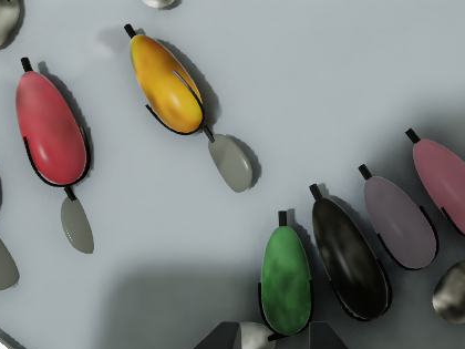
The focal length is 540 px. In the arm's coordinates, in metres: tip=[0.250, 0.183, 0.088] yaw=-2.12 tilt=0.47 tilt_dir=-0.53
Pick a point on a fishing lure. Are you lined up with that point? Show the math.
Fishing lure: pixel (462, 285)
Where the gripper would land: (280, 329)
Gap right in the image: about 0.048 m
Gap up in the image: about 0.011 m
Image right, in the arm's axes = (cos(yaw), sin(yaw)) = (cos(-2.12), sin(-2.12)) = (-0.522, -0.853)
Image up, in the arm's axes = (-sin(yaw), cos(yaw)) = (0.853, -0.522)
Move = gap right * image right + gap up * image up = 0.048 * (-0.522, -0.853) + 0.011 * (0.853, -0.522) = (-0.016, -0.047) m
Target = tip + move = (0.250, 0.183) + (-0.016, -0.047) = (0.234, 0.136) m
Distance to move = sqrt((-0.016)^2 + (-0.047)^2) = 0.050 m
Lined up (within 0.02 m)? 0.050 >= 0.02, so no
